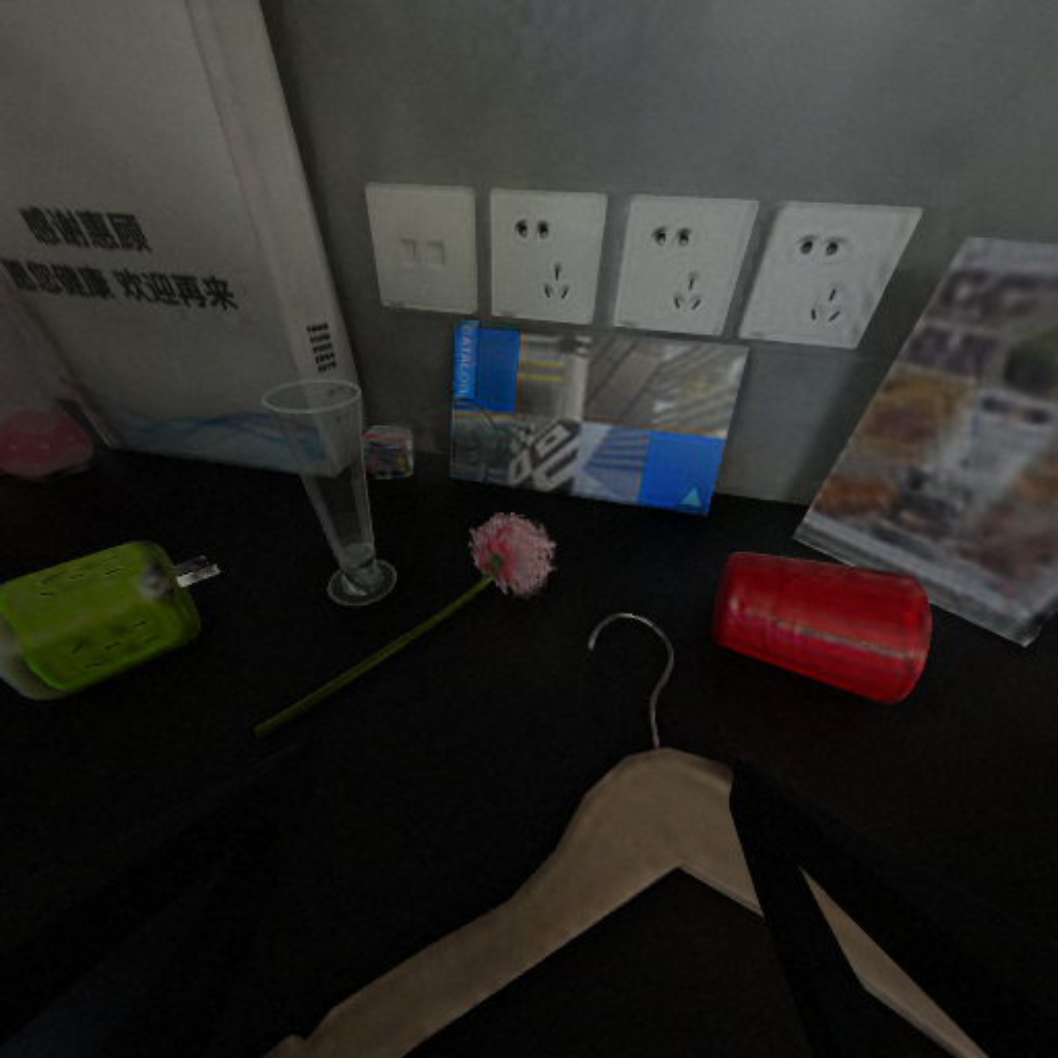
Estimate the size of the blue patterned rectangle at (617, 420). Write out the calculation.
True span ≈ 25.0 cm
Edges: (452, 405), (726, 431)
Apparent span = √((726 - 452)² + (431 - 405)²) = 275 px
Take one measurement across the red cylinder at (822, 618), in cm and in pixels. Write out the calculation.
True span ≈ 6.5 cm
Edges: (814, 679), (830, 564)
Apparent span = √((830 - 814)² + (679 - 564)²) = 116 px
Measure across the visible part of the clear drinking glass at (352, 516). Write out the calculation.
True span ≈ 14.6 cm
Edges: (305, 380), (381, 598)
Apparent span = √((381 - 305)² + (598 - 380)²) = 231 px
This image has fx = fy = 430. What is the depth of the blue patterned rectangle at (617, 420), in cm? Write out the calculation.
Depth = focal length · true span / apparent span = 430 · 25.0 / 275 = 39.1 cm
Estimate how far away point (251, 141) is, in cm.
28.4
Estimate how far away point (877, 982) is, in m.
0.150
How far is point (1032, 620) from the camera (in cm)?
28.0
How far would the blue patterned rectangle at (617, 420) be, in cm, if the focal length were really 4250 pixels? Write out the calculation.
Depth = focal length · true span / apparent span = 4250 · 25.0 / 275 = 386.4 cm
